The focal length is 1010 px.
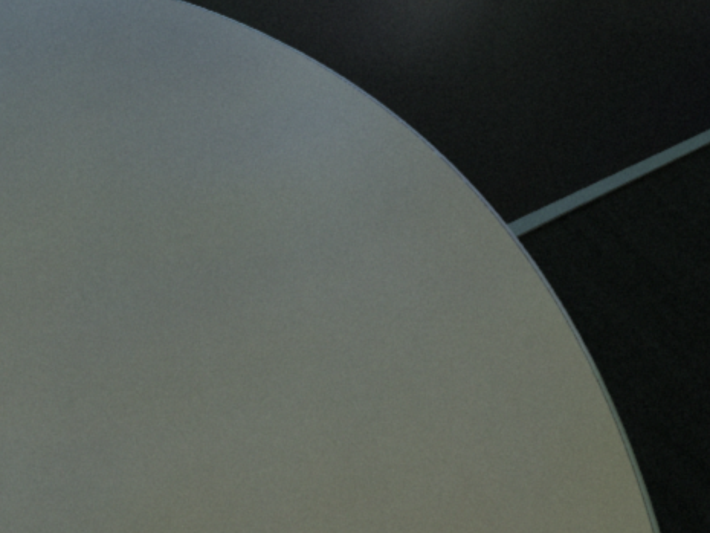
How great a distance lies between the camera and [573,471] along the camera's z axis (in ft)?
1.22

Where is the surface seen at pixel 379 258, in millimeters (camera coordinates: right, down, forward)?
(11, -3, 452)

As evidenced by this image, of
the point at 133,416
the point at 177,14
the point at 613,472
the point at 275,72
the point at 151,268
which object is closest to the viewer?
the point at 613,472

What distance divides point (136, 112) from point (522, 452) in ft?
0.92

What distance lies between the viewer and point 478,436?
384 millimetres

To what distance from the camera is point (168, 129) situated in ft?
1.72

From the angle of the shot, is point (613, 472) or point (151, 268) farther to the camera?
point (151, 268)

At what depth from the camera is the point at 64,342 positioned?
428mm

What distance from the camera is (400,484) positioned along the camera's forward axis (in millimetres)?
371

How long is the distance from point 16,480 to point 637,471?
230 mm

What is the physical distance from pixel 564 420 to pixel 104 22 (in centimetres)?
37.0

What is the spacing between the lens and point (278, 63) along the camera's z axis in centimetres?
56.1

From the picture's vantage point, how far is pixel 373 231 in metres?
0.47

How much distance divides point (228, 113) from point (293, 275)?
0.12 meters

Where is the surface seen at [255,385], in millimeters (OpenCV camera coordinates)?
(-39, 48, 407)

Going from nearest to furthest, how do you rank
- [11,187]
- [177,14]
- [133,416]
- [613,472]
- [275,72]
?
[613,472] < [133,416] < [11,187] < [275,72] < [177,14]

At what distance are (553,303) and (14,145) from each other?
0.929 ft

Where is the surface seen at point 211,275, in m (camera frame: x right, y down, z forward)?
(-0.063, 0.004, 0.450)

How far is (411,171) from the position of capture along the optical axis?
0.49 m

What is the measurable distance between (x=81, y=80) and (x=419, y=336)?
258mm

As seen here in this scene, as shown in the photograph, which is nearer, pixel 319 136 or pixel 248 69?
pixel 319 136

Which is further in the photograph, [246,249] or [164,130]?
[164,130]

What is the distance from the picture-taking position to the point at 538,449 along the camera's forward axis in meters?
0.38
